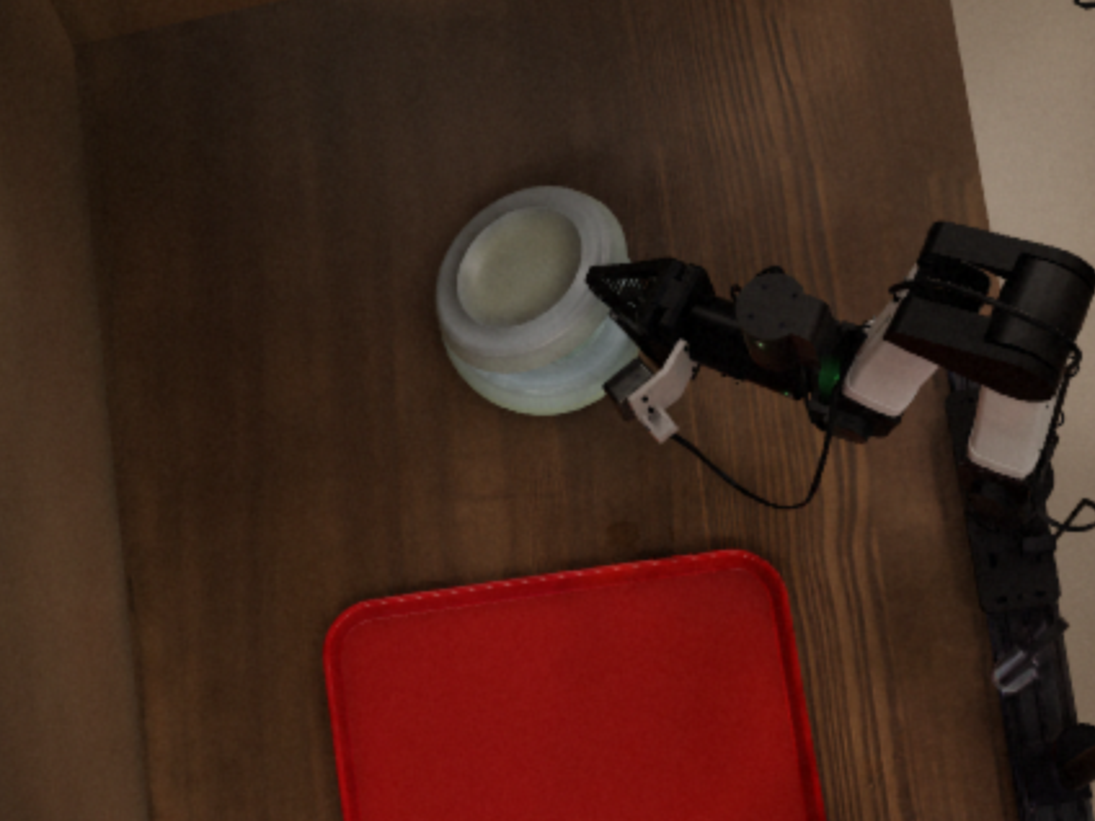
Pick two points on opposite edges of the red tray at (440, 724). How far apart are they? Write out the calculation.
Actual size ≈ 40.9 cm
Opposite edges: (338, 778), (808, 711)
Size in pixels = √((808 - 338)² + (778 - 711)²) = 475 px
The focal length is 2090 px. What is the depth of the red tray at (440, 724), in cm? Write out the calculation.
Depth = focal length × actual size / size in pixels = 2090 × 40.9 / 475 = 180.0 cm
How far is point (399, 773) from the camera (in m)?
1.804
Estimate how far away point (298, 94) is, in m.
1.911
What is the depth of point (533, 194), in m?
1.843
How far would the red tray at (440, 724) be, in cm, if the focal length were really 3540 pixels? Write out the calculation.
Depth = focal length × actual size / size in pixels = 3540 × 40.9 / 475 = 304.8 cm
